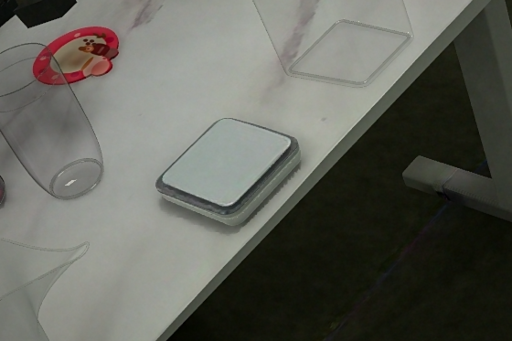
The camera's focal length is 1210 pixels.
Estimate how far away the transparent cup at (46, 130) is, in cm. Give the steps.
Real size: about 16.7 cm
Edges: (4, 50), (81, 195)
Apparent size = sqrt((81 - 4)^2 + (195 - 50)^2) = 164 px
Distance from the camera = focal length * real size / apparent size = 1210 * 16.7 / 164 = 123.2 cm
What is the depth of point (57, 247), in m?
1.23
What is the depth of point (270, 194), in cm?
119.4
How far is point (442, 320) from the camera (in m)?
1.98
